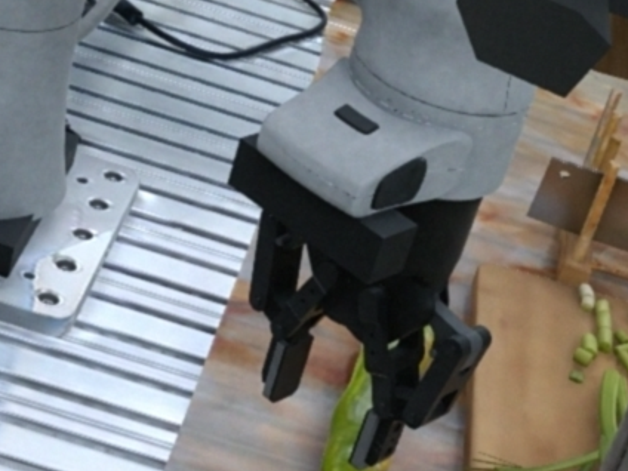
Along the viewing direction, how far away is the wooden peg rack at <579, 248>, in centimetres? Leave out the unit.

149

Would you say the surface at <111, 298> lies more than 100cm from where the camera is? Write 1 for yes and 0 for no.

1

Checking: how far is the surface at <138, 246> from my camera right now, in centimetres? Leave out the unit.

140

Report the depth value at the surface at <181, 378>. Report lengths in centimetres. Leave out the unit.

126

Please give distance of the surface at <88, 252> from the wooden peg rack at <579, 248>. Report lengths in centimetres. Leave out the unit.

40

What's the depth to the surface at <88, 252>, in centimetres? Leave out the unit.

133

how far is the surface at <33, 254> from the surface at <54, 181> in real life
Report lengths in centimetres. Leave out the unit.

5

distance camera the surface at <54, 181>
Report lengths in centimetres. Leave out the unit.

132

